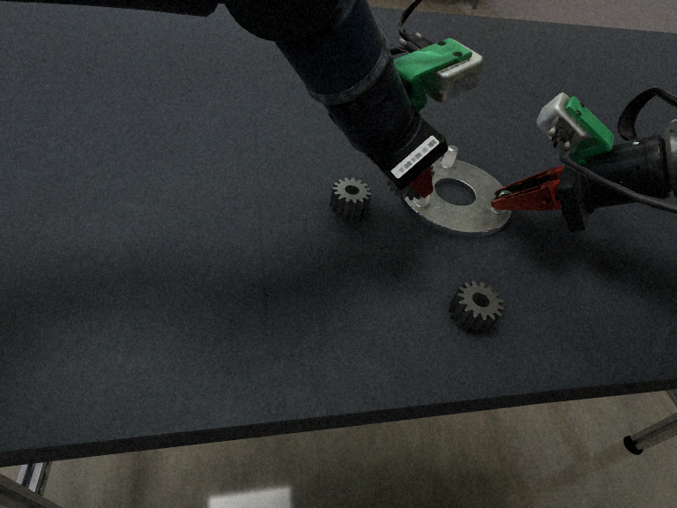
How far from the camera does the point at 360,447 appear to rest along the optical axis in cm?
115.1

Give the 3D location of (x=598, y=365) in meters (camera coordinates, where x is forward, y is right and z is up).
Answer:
(0.365, 0.231, -0.099)

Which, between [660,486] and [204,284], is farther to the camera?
[660,486]

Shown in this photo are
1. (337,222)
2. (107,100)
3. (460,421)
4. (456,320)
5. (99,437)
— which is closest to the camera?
(99,437)

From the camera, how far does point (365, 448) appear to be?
115.1 centimetres

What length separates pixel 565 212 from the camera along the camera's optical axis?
0.386 meters

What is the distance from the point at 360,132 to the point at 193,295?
7.81 inches

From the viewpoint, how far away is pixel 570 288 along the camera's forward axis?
423 mm

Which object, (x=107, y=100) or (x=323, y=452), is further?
(x=323, y=452)

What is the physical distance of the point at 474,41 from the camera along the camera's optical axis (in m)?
0.858

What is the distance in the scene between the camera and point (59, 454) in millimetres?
281

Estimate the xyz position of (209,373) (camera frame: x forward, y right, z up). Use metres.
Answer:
(0.315, -0.099, -0.091)

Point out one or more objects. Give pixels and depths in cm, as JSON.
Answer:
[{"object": "gear", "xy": [470, 311], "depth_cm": 35.9}]

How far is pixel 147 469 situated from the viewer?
104.9cm

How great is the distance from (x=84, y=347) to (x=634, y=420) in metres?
1.583

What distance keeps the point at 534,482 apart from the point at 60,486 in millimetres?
1237

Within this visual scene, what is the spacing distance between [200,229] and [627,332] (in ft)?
1.400

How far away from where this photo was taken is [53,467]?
1.025 metres
